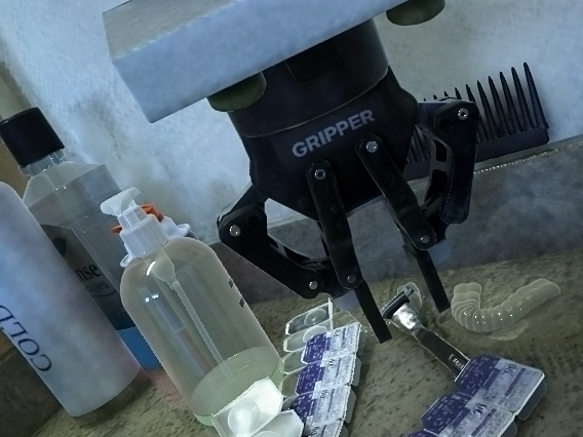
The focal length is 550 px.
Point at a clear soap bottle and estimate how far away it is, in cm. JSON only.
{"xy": [178, 282], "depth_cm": 36.3}
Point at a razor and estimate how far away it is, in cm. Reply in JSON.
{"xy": [447, 353], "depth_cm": 33.9}
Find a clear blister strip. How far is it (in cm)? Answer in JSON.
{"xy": [246, 430], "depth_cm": 34.8}
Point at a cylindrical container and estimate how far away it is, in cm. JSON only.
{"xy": [81, 385], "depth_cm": 48.3}
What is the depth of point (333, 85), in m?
0.216
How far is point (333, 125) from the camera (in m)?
0.248
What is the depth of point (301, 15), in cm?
14.8
